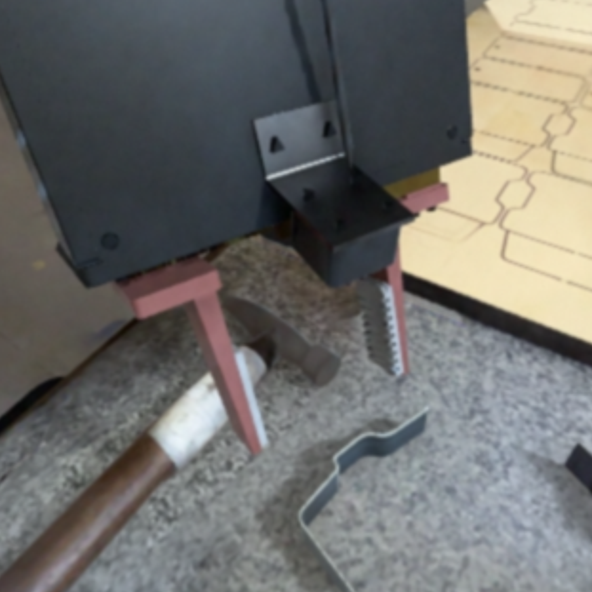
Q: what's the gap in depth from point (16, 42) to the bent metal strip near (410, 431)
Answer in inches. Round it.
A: 6
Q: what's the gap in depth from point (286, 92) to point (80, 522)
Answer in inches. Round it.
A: 4
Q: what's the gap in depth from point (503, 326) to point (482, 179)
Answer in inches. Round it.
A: 3
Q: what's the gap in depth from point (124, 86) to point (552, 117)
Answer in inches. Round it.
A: 13
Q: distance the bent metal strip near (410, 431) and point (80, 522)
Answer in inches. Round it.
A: 7
